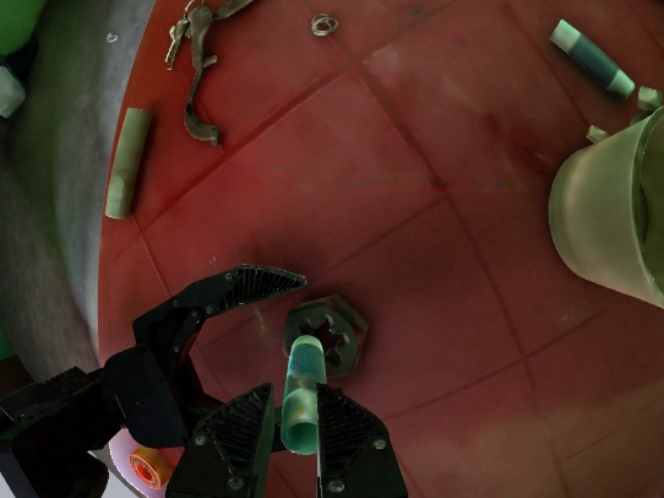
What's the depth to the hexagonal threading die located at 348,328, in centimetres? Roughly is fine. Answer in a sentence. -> From the viewpoint of this photo, the hexagonal threading die located at 348,328 is 21 cm away.
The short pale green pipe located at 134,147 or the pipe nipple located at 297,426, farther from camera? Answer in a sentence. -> Depth comparison of the short pale green pipe located at 134,147 and the pipe nipple located at 297,426: the farther is the short pale green pipe.
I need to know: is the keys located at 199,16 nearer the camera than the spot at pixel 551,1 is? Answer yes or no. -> no
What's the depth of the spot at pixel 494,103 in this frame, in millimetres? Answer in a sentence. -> The spot at pixel 494,103 has a depth from the camera of 189 mm.
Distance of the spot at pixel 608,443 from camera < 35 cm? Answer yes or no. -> yes
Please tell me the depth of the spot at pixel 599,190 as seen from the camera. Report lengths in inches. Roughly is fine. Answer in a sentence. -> Relative to the camera, the spot at pixel 599,190 sits at a depth of 5 in.
